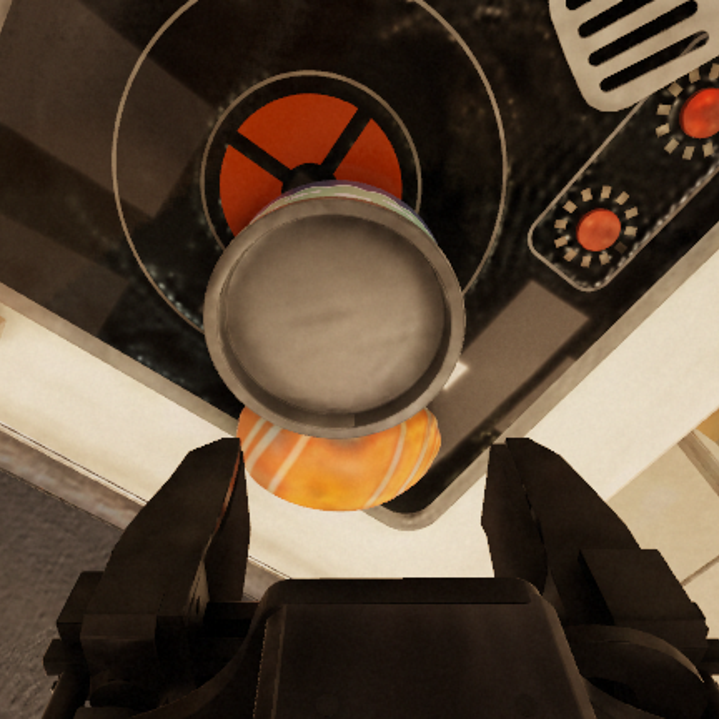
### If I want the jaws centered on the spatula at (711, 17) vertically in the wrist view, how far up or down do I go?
Up by 90 mm

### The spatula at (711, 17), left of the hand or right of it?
Right

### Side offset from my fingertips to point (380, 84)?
Right by 3 mm

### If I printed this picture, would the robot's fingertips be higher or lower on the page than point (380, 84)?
Lower

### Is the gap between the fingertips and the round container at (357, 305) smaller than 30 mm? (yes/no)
No

